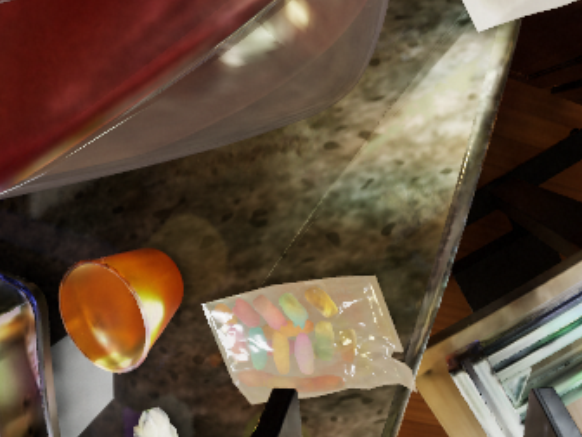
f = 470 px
From where the picture was taken, the plastic snack bag at (x=359, y=328) is about 339 millimetres away.
The segment joining the orange cup at (x=96, y=292) and the plastic snack bag at (x=359, y=328) has a length of 207 millimetres.
Of the orange cup at (x=96, y=292) and the water filter pitcher at (x=264, y=87), the one sitting further away is the orange cup.
The distance of the water filter pitcher at (x=264, y=87) from the spot at (x=73, y=238) is about 324 millimetres.
Relative to the camera, the spot at (x=442, y=94) sits at a depth of 311 millimetres.
From the viewpoint of this photo, the spot at (x=52, y=352) is 427 millimetres away.
In camera coordinates, the spot at (x=394, y=177) has a depth of 329 millimetres.
From the lens, the spot at (x=302, y=276) is about 357 millimetres away.
